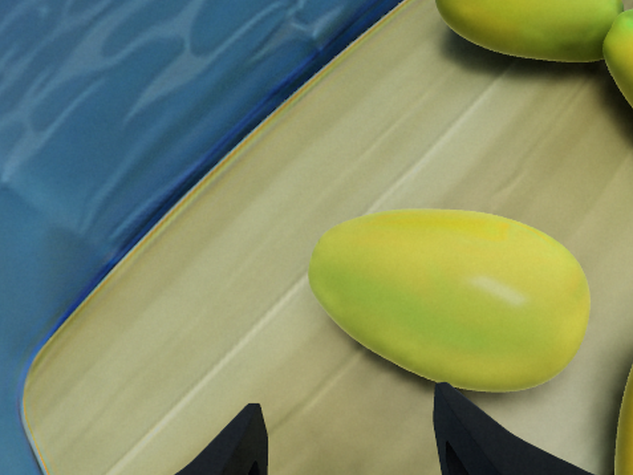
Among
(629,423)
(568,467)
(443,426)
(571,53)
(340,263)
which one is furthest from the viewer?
(571,53)

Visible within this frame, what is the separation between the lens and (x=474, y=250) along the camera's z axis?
0.144 m

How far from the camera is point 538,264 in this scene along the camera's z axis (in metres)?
0.136

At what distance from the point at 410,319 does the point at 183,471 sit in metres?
0.094

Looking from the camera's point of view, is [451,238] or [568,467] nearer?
[568,467]

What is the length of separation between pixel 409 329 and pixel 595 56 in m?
0.189

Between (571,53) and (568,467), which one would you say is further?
(571,53)

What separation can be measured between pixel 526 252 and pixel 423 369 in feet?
0.176

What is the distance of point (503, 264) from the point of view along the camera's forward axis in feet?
0.452

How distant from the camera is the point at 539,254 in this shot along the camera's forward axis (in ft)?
0.455

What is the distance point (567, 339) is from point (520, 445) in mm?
79

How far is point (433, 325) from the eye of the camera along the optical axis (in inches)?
5.67

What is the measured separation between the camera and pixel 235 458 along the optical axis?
83 millimetres

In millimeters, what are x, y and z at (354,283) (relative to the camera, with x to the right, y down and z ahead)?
(14, 16, 165)

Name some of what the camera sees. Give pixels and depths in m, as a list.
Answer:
- yellow papaya [518, 284]: 0.134 m

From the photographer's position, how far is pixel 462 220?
0.156 meters

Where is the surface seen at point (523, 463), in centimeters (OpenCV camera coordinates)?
(3.1, 3.6, 6.2)

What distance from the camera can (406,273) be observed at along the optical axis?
5.97 inches
